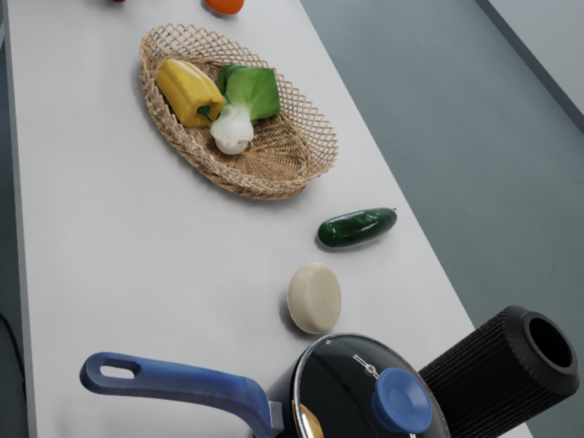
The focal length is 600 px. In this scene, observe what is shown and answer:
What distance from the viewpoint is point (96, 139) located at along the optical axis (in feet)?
2.29

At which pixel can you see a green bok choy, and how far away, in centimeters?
[255,90], 83.9 centimeters

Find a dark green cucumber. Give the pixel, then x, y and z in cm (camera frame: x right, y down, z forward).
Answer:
(349, 230), at (7.4, 1.5, 78.1)

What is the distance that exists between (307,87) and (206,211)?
428 millimetres

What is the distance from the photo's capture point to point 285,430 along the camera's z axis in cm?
49.4

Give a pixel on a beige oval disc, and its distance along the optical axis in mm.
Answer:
(320,291), 656 mm

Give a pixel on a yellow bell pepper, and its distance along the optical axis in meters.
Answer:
(200,95), 0.757 meters

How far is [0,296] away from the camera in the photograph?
1.32 meters

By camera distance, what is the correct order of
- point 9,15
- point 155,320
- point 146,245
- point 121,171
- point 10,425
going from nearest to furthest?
point 155,320 → point 146,245 → point 121,171 → point 9,15 → point 10,425

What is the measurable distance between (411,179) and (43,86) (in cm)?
214.4

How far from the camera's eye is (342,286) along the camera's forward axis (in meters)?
0.76

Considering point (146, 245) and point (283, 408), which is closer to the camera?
point (283, 408)

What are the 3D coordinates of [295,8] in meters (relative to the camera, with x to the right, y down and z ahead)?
(0.007, -0.440, 1.253)

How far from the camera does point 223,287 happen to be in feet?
2.15

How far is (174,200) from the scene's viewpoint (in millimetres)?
702

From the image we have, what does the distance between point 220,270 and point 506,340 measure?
30.6 cm

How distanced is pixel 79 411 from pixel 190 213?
275mm

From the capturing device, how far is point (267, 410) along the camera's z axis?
490 millimetres

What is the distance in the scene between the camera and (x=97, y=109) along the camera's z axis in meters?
0.73

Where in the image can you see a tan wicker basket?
[270,163]

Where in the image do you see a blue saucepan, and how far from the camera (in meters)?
[213, 389], 0.444 meters

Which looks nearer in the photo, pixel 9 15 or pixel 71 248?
pixel 71 248

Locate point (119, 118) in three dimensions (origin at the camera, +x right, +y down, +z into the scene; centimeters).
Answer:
(-21.3, -12.5, 74.3)
